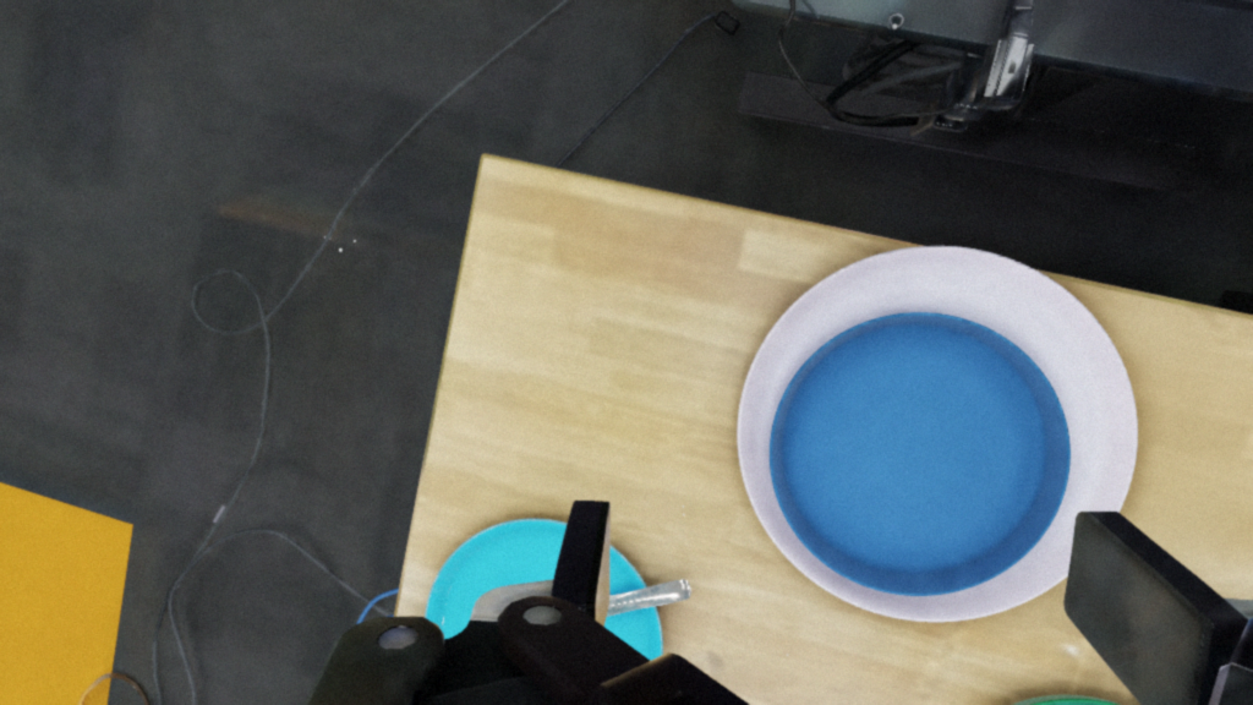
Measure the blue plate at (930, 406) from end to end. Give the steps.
True span ≈ 18.6 cm
Edges: (769, 454), (1070, 454)
Apparent span = 1070 - 769 = 301 px
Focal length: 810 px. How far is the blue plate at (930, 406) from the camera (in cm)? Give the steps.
Distance from the camera = focal length · true span / apparent span = 810 · 18.6 / 301 = 50.1 cm
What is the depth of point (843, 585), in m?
0.545
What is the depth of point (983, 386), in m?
0.526
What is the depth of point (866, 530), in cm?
54.7
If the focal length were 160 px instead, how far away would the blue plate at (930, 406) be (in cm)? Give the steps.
Distance from the camera = focal length · true span / apparent span = 160 · 18.6 / 301 = 9.9 cm
